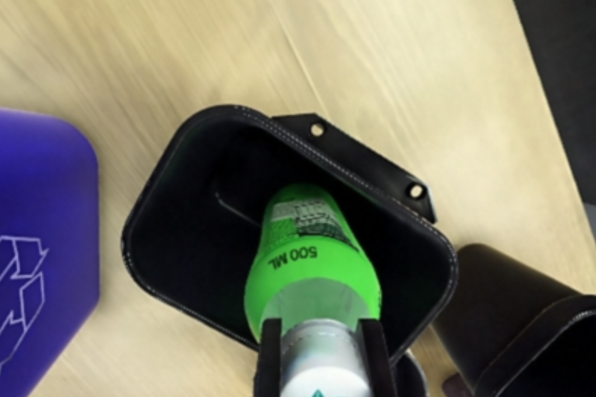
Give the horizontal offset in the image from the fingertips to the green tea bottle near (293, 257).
left 0.9 centimetres
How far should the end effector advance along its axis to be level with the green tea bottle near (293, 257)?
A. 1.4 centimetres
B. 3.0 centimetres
B.
